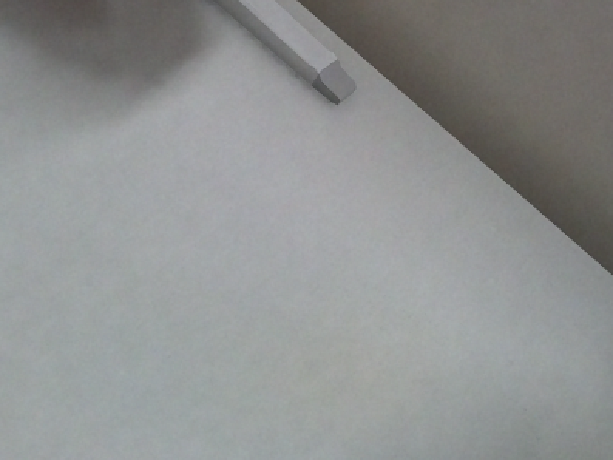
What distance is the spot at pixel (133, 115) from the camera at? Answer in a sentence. I'd estimate 71.6 centimeters.
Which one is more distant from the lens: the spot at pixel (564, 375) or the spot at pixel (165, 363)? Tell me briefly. The spot at pixel (564, 375), I'd say.
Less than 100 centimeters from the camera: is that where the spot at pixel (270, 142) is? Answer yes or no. yes
